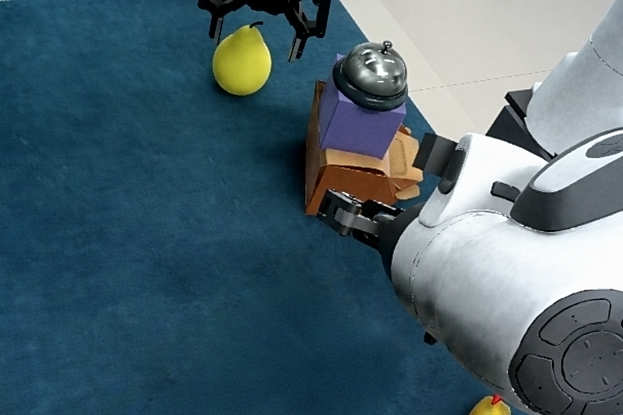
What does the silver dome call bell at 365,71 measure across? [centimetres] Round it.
7

